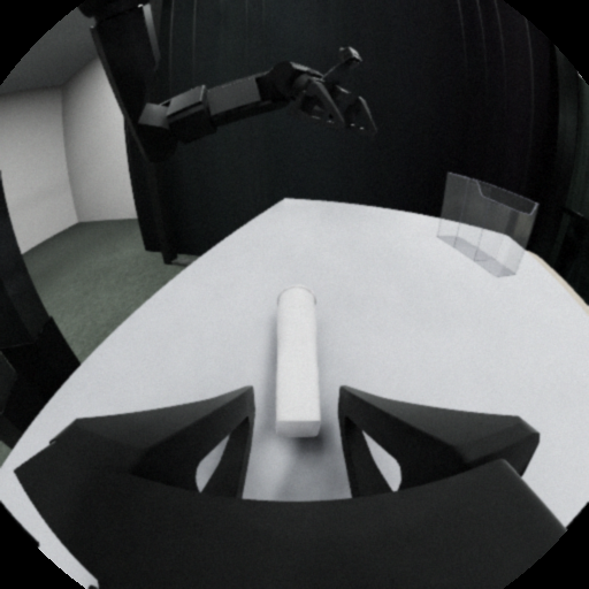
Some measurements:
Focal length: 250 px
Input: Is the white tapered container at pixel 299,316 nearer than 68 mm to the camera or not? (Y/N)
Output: N
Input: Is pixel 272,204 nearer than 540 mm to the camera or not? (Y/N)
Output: N
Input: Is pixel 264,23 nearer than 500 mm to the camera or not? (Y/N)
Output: N
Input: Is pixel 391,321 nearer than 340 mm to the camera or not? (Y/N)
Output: Y
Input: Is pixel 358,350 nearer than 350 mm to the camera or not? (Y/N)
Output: Y
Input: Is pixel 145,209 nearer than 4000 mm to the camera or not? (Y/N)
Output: Y
